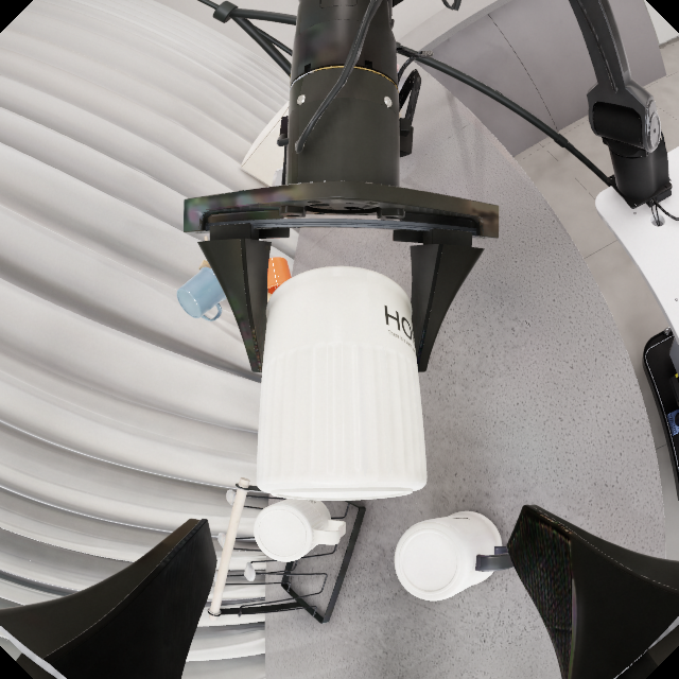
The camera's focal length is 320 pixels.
Approach-axis distance from fingertips to the white cup at (340, 379), please. No need to be exact. Say it as you would aloud.

Five centimetres.

Give the fingertip-relative position of the spot at (593, 294), gripper frame. No need to be exact. Say it as you would aloud.

Twenty-nine centimetres to the right; nine centimetres up; twenty-two centimetres forward.

Which would be closer to the fingertips, the spot at (380, 432) or the spot at (353, 537)?

The spot at (380, 432).

To point the jaws dead-on at the white cup at (340, 379), how much should they move horizontally and vertically in the end effector's frame? No need to be exact. Say it as you would aloud.

One centimetre to the left; four centimetres up.

Would a 60 centimetres advance of the TCP along its approach vector fall short of the black cup rack at (232, 500)?

No.

Side offset from my fingertips to the black cup rack at (232, 500)? No need to be exact. Say it as you would aloud.

Seventeen centimetres to the left.

